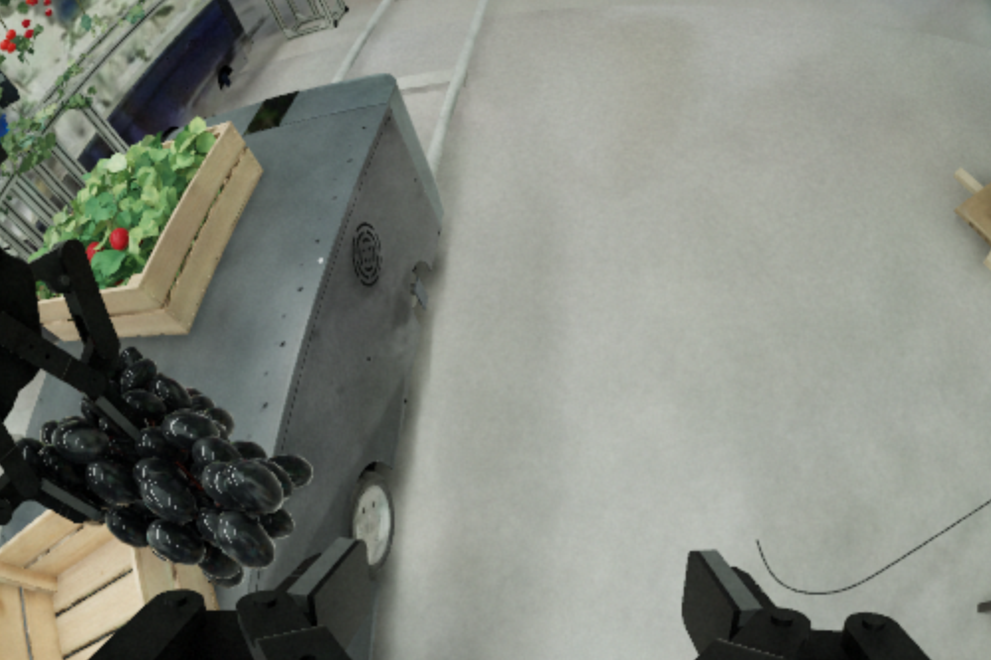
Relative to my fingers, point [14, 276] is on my left.
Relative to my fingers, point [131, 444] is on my left.
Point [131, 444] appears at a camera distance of 214 millimetres.
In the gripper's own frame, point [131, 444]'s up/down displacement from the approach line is 16 millimetres up.
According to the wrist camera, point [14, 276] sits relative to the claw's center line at 95 millimetres up.
